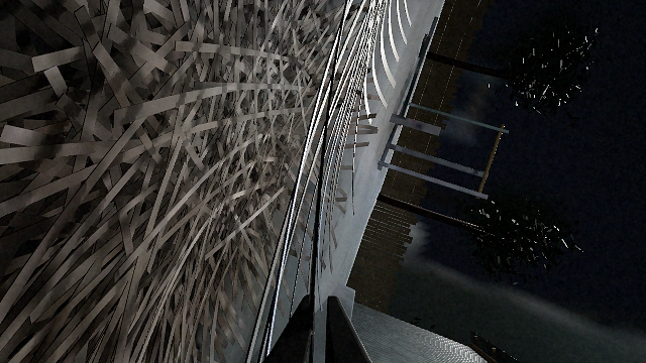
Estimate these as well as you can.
- Point (270,258) — depth (meters)?
- Approximately 0.673 metres.
- Report the depth value at point (149,172). Report lengths in meters.
- Close to 0.267 metres.
- Not the pixel distance, the real one: how far is point (133,358) from point (98,194) (meters)?
- Approximately 0.197 metres.
- Is the distance from the camera to point (95,350) smaller than the distance from the camera to point (106,346)? Write 1 for yes and 0 for no.
- 1
